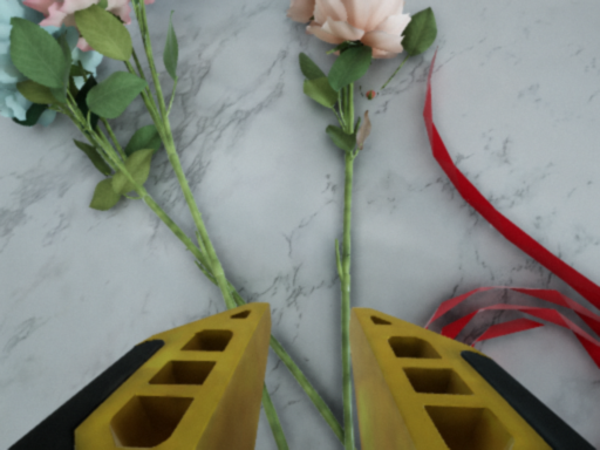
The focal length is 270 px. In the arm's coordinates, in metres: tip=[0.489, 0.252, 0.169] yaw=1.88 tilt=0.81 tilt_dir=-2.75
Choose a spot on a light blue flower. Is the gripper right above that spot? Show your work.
Light blue flower: at (39, 63)
Where the gripper would land: (321, 316)
Error right in the image ≈ -0.202 m
Error up in the image ≈ 0.170 m
Image right, in the arm's axes = (cos(yaw), sin(yaw)) = (cos(1.88), sin(1.88)) = (-0.304, 0.953)
Image up, in the arm's axes = (-sin(yaw), cos(yaw)) = (-0.953, -0.304)
Move = error right × image right + error up × image up = -0.202 × (-0.304, 0.953) + 0.170 × (-0.953, -0.304) = (-0.101, -0.244) m
Goal = tip + move = (0.489, 0.252) + (-0.101, -0.244) = (0.388, 0.008) m
Distance to move = √((-0.101)² + (-0.244)²) = 0.264 m
Lined up (within 0.02 m)? 0.264 ≥ 0.02, so no
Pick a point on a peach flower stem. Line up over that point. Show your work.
Peach flower stem: at (354, 21)
Where the gripper would land: (321, 316)
Error right in the image ≈ 0.025 m
Error up in the image ≈ 0.194 m
Image right, in the arm's axes = (cos(yaw), sin(yaw)) = (cos(1.88), sin(1.88)) = (-0.304, 0.953)
Image up, in the arm's axes = (-sin(yaw), cos(yaw)) = (-0.953, -0.304)
Move = error right × image right + error up × image up = 0.025 × (-0.304, 0.953) + 0.194 × (-0.953, -0.304) = (-0.192, -0.035) m
Goal = tip + move = (0.489, 0.252) + (-0.192, -0.035) = (0.297, 0.217) m
Distance to move = √((-0.192)² + (-0.035)²) = 0.195 m
Lined up to begin with (within 0.02 m)? 0.195 ≥ 0.02, so no
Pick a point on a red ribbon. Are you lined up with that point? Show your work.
Red ribbon: at (440, 154)
Where the gripper would land: (321, 316)
Error right in the image ≈ 0.080 m
Error up in the image ≈ 0.107 m
Image right, in the arm's axes = (cos(yaw), sin(yaw)) = (cos(1.88), sin(1.88)) = (-0.304, 0.953)
Image up, in the arm's axes = (-sin(yaw), cos(yaw)) = (-0.953, -0.304)
Move = error right × image right + error up × image up = 0.080 × (-0.304, 0.953) + 0.107 × (-0.953, -0.304) = (-0.126, 0.044) m
Goal = tip + move = (0.489, 0.252) + (-0.126, 0.044) = (0.363, 0.296) m
Distance to move = √((-0.126)² + 0.044²) = 0.133 m
Lined up (within 0.02 m)? 0.133 ≥ 0.02, so no
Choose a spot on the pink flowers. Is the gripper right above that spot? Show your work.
Pink flowers: at (89, 24)
Where the gripper would land: (321, 316)
Error right in the image ≈ -0.165 m
Error up in the image ≈ 0.199 m
Image right, in the arm's axes = (cos(yaw), sin(yaw)) = (cos(1.88), sin(1.88)) = (-0.304, 0.953)
Image up, in the arm's axes = (-sin(yaw), cos(yaw)) = (-0.953, -0.304)
Move = error right × image right + error up × image up = -0.165 × (-0.304, 0.953) + 0.199 × (-0.953, -0.304) = (-0.139, -0.218) m
Goal = tip + move = (0.489, 0.252) + (-0.139, -0.218) = (0.350, 0.034) m
Distance to move = √((-0.139)² + (-0.218)²) = 0.259 m
Lined up (within 0.02 m)? 0.259 ≥ 0.02, so no
